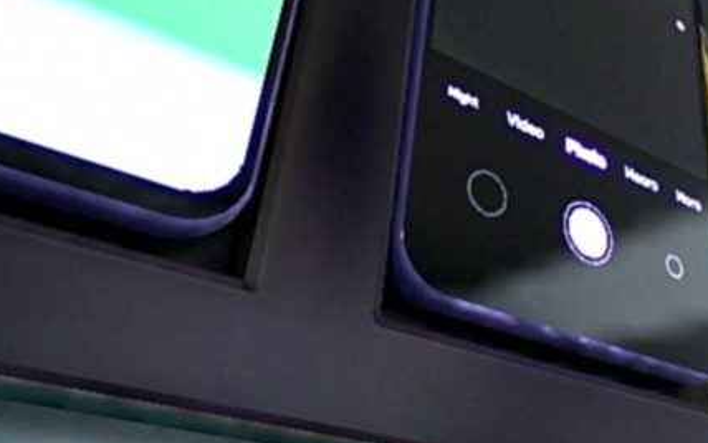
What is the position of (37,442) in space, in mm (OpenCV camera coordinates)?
(-38, 27, 88)

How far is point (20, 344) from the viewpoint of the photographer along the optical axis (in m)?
0.07

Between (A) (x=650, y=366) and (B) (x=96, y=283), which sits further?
(A) (x=650, y=366)

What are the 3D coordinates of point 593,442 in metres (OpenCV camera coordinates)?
(0.036, 0.033, 0.102)

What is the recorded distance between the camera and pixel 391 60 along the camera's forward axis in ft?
0.36

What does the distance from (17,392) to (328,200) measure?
0.141 ft

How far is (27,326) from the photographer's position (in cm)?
7.4

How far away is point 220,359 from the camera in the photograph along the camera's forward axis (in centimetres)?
8.1

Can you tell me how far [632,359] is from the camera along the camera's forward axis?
0.11m

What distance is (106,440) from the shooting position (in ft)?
0.30

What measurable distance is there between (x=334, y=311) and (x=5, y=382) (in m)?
0.04

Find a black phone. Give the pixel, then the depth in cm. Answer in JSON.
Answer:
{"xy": [601, 214], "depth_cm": 12.0}

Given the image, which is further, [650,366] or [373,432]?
[650,366]

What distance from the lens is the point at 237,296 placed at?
85 mm

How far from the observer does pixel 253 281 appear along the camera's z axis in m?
0.09
